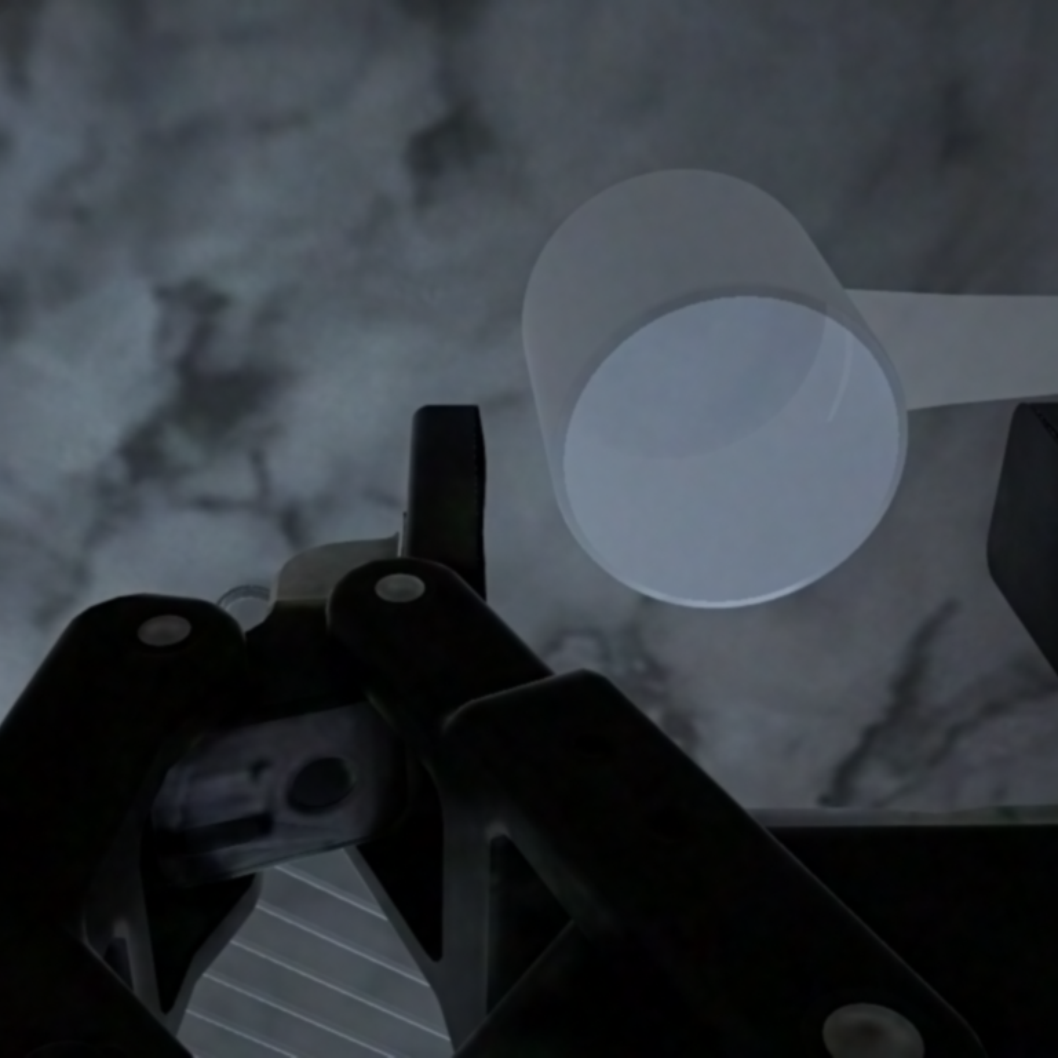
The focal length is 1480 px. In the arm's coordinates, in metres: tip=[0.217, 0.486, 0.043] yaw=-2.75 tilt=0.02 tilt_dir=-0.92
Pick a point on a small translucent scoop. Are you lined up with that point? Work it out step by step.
Small translucent scoop: at (685, 343)
Spot straight below the gripper: (718, 435)
Offset right in the picture: about -0.005 m
Offset up in the picture: about 0.012 m
Picture right, in the arm's axes = (cos(yaw), sin(yaw)) = (cos(-2.75), sin(-2.75)) = (-0.924, -0.382)
Picture up, in the arm's axes = (-sin(yaw), cos(yaw)) = (0.382, -0.924)
Move = offset right * picture right + offset up * picture up = -0.005 * (-0.924, -0.382) + 0.012 * (0.382, -0.924) = (0.009, -0.009) m
Target = tip + move = (0.217, 0.486) + (0.009, -0.009) = (0.226, 0.477) m
Length of the move = sqrt(0.009^2 + (-0.009)^2) = 0.013 m
Lined up (within 0.02 m)? 0.013 < 0.02, so yes
